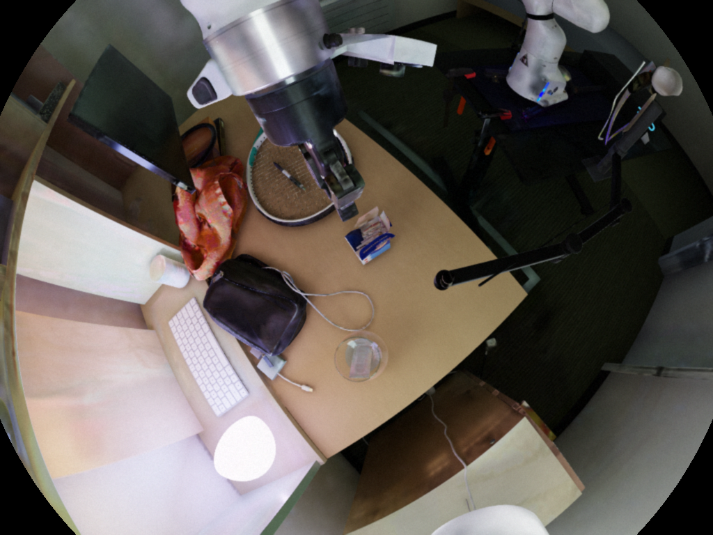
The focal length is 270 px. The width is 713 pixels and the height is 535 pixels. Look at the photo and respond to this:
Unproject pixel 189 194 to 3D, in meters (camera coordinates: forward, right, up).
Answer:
(0.565, -0.423, 0.185)

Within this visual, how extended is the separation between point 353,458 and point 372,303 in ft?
3.429

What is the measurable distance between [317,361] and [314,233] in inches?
10.92

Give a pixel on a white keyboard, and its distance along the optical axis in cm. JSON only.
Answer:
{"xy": [207, 371], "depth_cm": 52.4}

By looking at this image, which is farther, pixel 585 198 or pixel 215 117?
pixel 585 198

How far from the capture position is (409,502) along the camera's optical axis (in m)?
0.450

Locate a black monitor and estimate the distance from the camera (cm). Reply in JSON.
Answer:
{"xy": [125, 95], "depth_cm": 34.7}

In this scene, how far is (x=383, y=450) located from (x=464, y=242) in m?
0.857

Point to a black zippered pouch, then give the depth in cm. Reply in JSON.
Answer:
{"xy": [267, 307], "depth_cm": 51.1}

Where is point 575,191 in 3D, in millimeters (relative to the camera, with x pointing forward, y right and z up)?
(1173, 1309, 456)

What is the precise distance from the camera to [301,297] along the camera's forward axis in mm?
518

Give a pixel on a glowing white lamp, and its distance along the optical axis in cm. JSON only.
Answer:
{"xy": [234, 460], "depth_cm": 37.0}

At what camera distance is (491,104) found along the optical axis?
0.601 m

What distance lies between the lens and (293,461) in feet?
1.504

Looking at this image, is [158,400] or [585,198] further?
[585,198]

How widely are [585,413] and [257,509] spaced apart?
1481mm

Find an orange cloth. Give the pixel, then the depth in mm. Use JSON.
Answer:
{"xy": [200, 250], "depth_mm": 608}

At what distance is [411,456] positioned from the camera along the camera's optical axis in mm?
684

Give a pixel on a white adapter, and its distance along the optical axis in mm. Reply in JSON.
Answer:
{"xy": [276, 367], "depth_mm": 518}

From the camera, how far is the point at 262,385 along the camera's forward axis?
508 mm

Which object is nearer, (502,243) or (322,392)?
(322,392)

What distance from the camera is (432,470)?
20.79 inches

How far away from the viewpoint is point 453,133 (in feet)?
4.799
